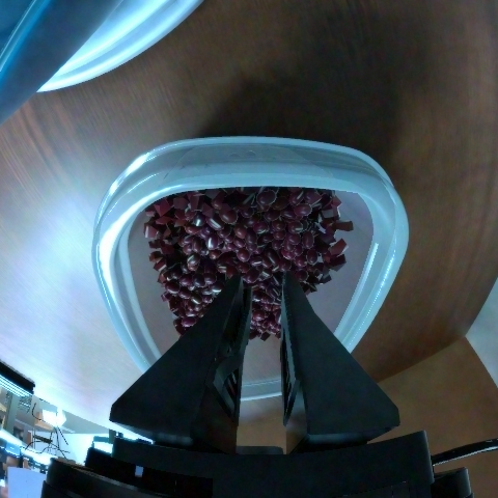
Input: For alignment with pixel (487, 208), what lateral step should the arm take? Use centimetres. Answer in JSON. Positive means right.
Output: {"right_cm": 22.2}
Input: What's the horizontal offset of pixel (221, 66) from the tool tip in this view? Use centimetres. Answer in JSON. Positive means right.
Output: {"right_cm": -2.2}
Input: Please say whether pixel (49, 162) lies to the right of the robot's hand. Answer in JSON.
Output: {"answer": false}
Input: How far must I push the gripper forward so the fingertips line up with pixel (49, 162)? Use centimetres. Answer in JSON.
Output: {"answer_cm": 3.3}
